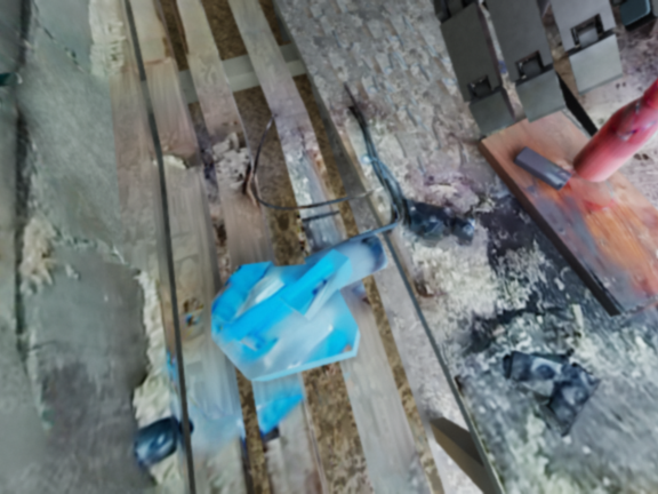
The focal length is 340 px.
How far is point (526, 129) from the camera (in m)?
0.569
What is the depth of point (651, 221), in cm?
49.9
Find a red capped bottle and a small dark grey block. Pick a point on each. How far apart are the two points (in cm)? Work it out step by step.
Red capped bottle: at (595, 159), depth ≈ 48.4 cm
Small dark grey block: at (546, 174), depth ≈ 51.7 cm
Gap across the image ≈ 5.4 cm
Depth gap = 51.7 − 48.4 = 3.3 cm
Distance = √(gap across the image² + depth gap²) = √(5.4² + 3.3²) = 6.3 cm
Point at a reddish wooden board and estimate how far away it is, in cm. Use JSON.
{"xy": [650, 253], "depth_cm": 48.1}
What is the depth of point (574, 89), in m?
1.567
